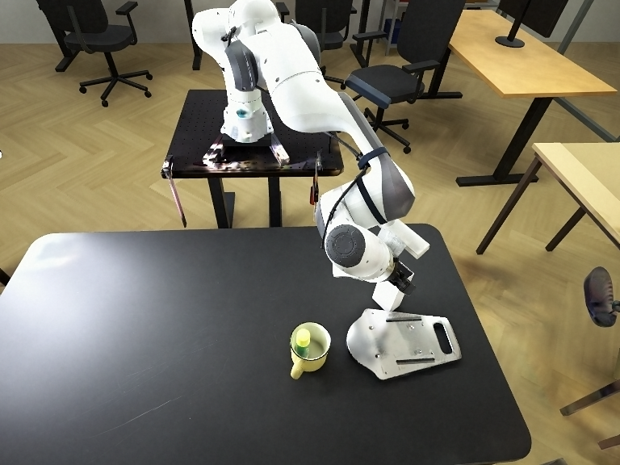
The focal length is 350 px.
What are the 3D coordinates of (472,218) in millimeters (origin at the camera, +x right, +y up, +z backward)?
(1075, 93, -2288)

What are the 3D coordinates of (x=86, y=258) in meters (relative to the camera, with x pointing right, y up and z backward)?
(-0.664, -0.078, -1.030)

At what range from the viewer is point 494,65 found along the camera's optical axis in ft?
7.116

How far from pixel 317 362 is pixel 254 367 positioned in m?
0.159

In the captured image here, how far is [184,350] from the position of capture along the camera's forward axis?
0.857m

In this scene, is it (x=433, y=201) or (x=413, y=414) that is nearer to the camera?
(x=413, y=414)

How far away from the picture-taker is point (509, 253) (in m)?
2.099

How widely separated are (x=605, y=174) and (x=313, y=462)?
5.207 feet

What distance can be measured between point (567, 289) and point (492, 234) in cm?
51.6

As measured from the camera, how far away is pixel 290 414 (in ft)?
2.531

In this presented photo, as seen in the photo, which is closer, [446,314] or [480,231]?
[446,314]

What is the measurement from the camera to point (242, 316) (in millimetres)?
926

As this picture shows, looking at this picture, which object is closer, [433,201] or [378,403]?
[378,403]

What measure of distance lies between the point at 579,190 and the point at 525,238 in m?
0.918

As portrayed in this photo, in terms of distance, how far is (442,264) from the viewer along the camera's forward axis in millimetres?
1078

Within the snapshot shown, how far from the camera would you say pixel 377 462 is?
718mm

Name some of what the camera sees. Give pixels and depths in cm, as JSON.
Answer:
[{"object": "silver metal plate", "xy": [374, 349], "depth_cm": 86.2}, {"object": "yellow cup", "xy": [323, 340], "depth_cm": 84.8}]

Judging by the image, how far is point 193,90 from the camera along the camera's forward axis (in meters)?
1.542
